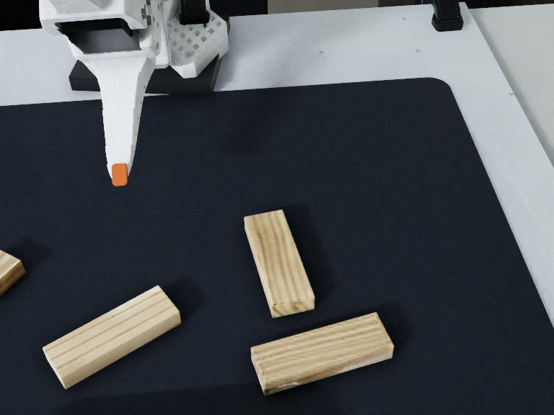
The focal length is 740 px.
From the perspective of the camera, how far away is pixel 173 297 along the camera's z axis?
0.39 metres

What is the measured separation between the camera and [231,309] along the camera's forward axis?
37.9 centimetres

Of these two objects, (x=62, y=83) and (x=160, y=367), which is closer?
(x=160, y=367)

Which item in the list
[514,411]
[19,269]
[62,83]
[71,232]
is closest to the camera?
[514,411]

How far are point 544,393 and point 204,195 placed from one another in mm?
214

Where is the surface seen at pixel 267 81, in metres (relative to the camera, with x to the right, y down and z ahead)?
(-0.007, -0.089, 0.525)

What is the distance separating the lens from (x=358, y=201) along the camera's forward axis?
0.43m

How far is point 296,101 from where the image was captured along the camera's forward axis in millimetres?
503

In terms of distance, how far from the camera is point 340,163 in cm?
45.7

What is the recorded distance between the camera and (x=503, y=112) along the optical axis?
0.49m

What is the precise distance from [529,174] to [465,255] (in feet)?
0.27

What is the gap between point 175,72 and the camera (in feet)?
1.69

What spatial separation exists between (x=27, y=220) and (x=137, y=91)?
4.11 inches

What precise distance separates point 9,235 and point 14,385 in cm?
10.2

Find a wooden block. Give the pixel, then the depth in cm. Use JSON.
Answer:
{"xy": [71, 362], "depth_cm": 34.6}

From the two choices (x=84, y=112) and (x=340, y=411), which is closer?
(x=340, y=411)

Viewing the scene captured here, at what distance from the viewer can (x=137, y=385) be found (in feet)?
1.14

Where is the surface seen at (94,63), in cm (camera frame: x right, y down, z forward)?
(-9.7, -7.7, 39.6)
